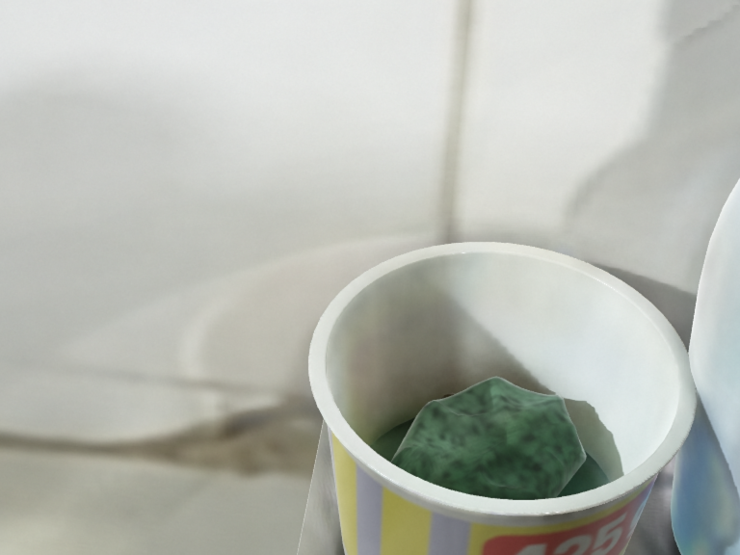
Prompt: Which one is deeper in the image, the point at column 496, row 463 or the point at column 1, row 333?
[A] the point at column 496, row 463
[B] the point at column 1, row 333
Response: [B] the point at column 1, row 333

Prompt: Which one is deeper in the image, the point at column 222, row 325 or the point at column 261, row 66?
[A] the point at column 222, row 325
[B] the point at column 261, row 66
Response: [A] the point at column 222, row 325

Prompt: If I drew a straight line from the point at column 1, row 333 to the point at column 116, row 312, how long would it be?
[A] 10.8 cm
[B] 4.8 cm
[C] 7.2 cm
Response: [B] 4.8 cm

